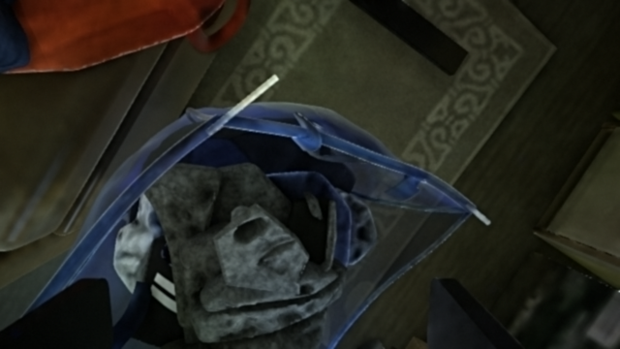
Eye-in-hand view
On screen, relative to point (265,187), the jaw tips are lower.
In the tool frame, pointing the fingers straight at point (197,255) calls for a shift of 10.5 cm to the left and 8.1 cm down.
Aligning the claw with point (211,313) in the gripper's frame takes 9.2 cm to the left and 14.3 cm down.
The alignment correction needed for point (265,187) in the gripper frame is 4.1 cm to the left and 2.2 cm down.
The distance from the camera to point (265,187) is 41.1 cm.
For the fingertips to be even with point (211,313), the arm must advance 23.7 cm.
